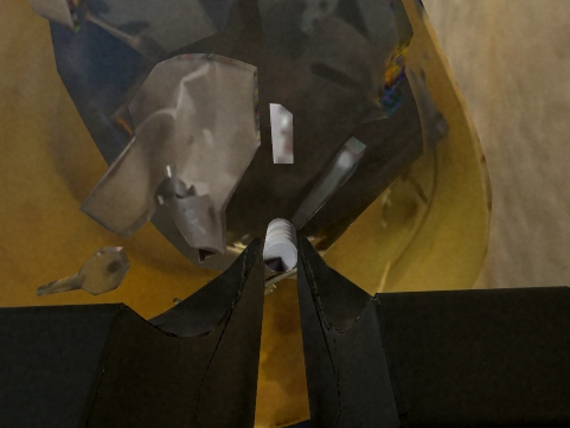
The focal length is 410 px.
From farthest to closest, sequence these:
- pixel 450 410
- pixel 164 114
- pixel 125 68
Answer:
pixel 125 68 > pixel 164 114 > pixel 450 410

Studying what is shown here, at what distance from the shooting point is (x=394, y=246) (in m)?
0.237

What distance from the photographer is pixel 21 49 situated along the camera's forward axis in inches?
8.40

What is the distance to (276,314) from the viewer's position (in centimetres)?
26.6

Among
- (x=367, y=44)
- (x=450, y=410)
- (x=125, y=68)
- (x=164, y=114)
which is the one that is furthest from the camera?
(x=125, y=68)

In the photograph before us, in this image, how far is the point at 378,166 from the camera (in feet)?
0.696

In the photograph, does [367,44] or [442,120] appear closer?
[367,44]

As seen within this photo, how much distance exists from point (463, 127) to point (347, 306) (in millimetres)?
103

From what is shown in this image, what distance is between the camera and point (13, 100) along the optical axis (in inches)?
8.83

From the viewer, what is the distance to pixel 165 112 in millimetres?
163

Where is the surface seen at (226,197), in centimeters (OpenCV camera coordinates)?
(-2.3, -0.7, 16.4)

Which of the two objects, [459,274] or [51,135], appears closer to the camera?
[459,274]

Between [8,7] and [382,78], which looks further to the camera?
[8,7]

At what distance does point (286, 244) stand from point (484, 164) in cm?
8.0

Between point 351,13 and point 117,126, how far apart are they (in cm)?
12.9

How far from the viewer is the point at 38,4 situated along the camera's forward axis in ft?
0.508

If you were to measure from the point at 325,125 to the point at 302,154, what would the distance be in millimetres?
26

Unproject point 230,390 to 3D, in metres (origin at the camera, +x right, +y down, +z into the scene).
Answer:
(-0.010, 0.034, 0.081)

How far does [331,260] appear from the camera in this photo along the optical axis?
28.2cm

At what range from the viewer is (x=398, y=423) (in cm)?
2.7

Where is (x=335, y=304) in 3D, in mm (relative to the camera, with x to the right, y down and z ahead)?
(10, 18, 80)

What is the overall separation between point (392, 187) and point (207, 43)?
0.483ft

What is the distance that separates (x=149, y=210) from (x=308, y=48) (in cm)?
9.8
